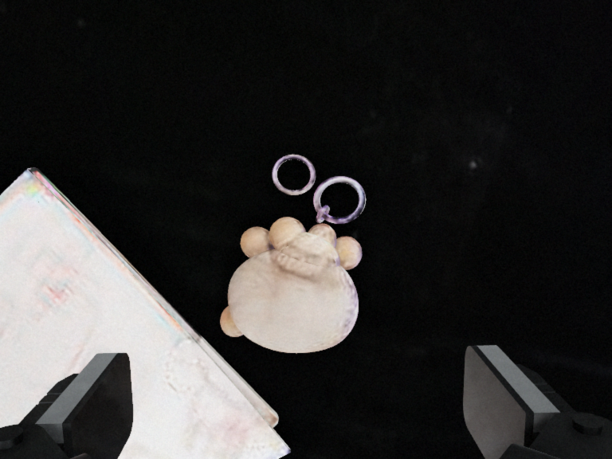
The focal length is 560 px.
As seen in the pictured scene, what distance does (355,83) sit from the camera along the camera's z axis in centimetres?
30.1

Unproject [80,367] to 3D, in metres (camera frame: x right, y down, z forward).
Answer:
(-0.128, 0.078, 0.317)

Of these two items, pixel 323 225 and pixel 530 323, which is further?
pixel 530 323

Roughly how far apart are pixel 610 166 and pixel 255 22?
0.211m

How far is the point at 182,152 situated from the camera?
0.306 m

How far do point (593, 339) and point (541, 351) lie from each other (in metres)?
0.031

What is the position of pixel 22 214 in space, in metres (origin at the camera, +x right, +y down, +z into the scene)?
(-0.153, -0.008, 0.302)

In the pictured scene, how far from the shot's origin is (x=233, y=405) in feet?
1.058

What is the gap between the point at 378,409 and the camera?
335 mm

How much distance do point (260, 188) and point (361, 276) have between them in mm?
76

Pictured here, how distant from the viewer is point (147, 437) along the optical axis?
32.5 cm

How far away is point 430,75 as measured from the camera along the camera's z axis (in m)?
0.301

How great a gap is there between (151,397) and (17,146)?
0.158m

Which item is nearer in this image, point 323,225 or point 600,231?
point 323,225

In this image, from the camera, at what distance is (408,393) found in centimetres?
33.4

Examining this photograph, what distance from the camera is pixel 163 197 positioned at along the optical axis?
31.0cm

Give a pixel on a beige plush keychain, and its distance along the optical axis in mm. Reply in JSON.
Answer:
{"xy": [268, 289], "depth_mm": 277}

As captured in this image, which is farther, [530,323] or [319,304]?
[530,323]
